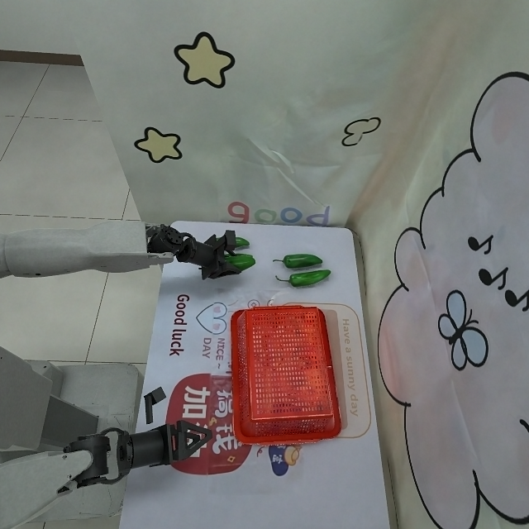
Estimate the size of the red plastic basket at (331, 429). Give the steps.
Real size ≈ 33.0 cm
Edge pixels: (280, 306), (288, 443)
Size in pixels = √((288 - 280)² + (443 - 306)²) = 137 px
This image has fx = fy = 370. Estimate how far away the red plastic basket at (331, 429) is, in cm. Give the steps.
Depth = focal length · real size / size in pixels = 370 · 33.0 / 137 = 89.1 cm
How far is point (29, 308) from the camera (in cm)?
179.7
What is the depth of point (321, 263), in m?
1.135
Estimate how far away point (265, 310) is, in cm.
96.1
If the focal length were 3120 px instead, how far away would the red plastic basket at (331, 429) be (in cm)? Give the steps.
Depth = focal length · real size / size in pixels = 3120 · 33.0 / 137 = 751.5 cm
